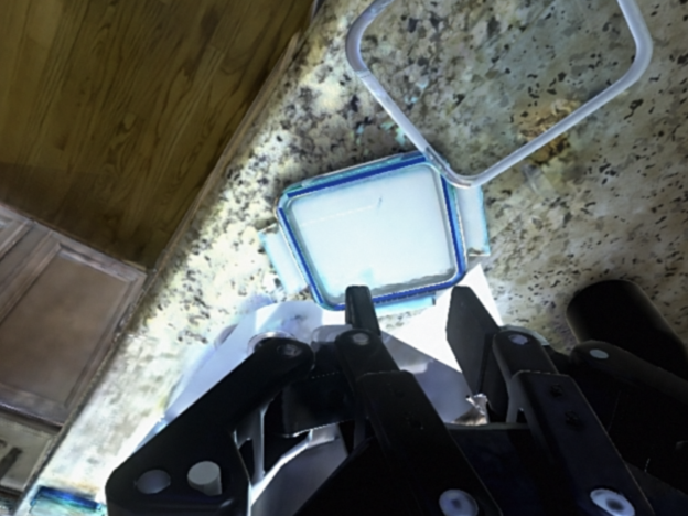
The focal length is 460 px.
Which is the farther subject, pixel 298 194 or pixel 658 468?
pixel 298 194

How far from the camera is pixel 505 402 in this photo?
0.127m

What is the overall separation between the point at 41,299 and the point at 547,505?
149.7 centimetres

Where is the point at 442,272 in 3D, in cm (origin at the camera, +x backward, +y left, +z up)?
(-52.2, -10.9, -1.6)

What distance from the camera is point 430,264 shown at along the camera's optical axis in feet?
1.682

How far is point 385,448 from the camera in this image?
0.084 meters

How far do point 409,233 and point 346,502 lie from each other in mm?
422

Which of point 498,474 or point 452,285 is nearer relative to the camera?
point 498,474

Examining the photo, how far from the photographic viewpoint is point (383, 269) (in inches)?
20.37

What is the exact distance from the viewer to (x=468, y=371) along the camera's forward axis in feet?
0.480

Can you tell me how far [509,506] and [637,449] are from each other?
64 mm

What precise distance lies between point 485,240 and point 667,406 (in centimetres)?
38.6

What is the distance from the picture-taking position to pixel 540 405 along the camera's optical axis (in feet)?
0.305

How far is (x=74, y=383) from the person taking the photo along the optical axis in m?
1.190

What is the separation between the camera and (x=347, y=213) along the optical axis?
472 mm

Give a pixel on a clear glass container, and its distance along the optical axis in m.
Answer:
(491,51), 0.378 m

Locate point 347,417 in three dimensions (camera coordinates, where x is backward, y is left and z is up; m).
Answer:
(-0.122, -0.001, -0.041)

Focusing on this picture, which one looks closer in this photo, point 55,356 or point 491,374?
point 491,374
